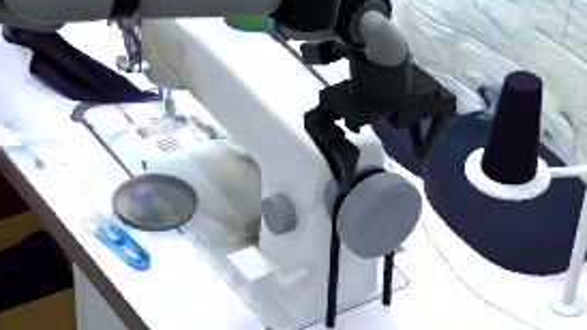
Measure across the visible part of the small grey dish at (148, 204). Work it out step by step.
Real size ~ 10.1 cm
Edge pixels: (111, 202), (199, 202)
Size in pixels = 199 - 111 = 88 px
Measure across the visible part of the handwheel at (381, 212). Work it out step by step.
Real size ~ 9.0 cm
Edge pixels: (347, 247), (411, 183)
Size in pixels = sqrt((411 - 347)**2 + (247 - 183)**2) = 91 px
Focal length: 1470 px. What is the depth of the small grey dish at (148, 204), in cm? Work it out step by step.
Distance from the camera = focal length * real size / size in pixels = 1470 * 10.1 / 88 = 168.7 cm
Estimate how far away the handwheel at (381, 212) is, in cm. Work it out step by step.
Distance from the camera = focal length * real size / size in pixels = 1470 * 9.0 / 91 = 145.4 cm
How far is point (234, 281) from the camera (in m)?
1.623
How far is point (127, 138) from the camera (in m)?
1.806
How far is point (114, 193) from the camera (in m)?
1.701
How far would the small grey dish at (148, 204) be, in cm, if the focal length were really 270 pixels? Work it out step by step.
Distance from the camera = focal length * real size / size in pixels = 270 * 10.1 / 88 = 31.0 cm
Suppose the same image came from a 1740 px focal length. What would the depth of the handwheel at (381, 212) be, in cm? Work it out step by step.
Distance from the camera = focal length * real size / size in pixels = 1740 * 9.0 / 91 = 172.1 cm
